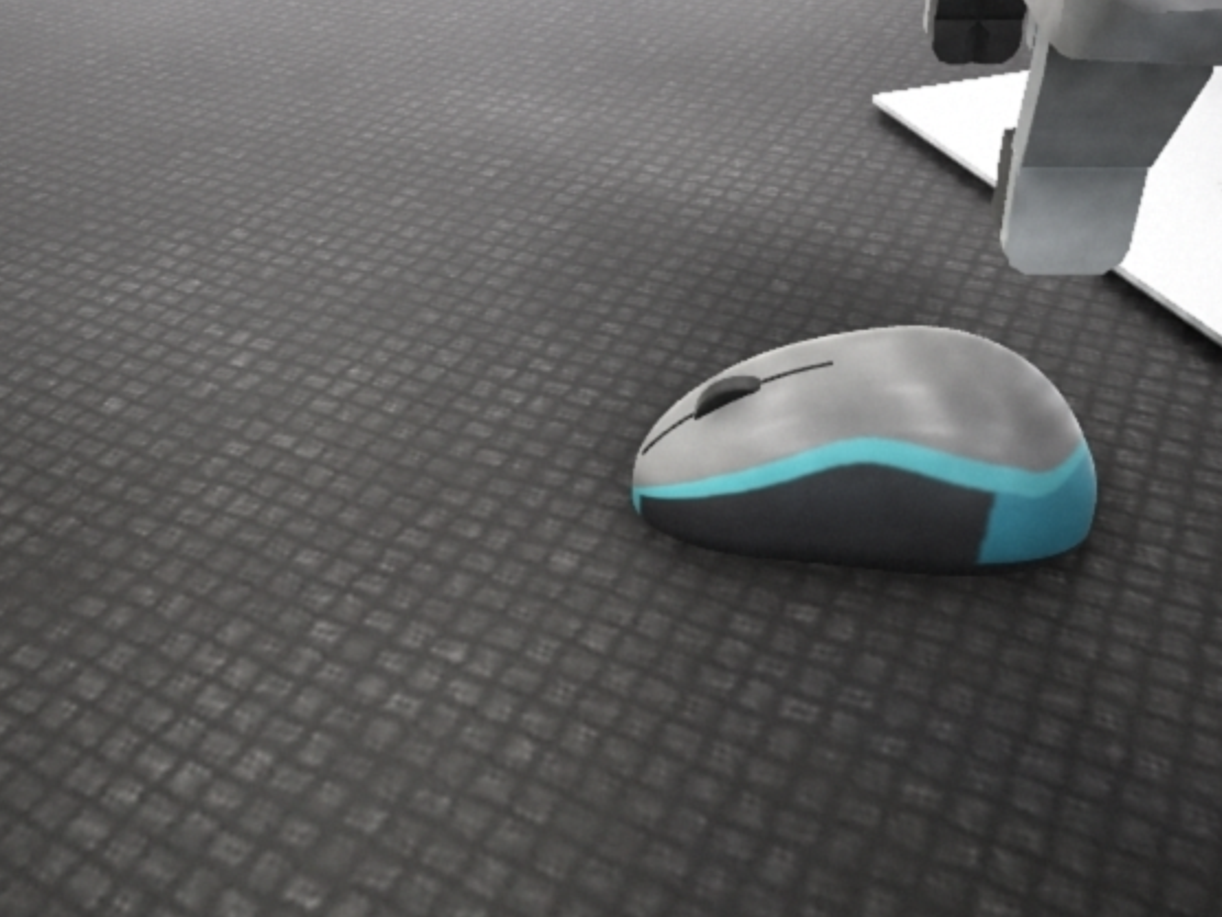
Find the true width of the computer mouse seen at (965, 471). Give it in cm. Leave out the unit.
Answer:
5.0
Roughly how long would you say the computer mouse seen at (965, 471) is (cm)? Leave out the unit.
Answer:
8.8
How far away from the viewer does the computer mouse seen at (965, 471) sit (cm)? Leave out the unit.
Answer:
25.3
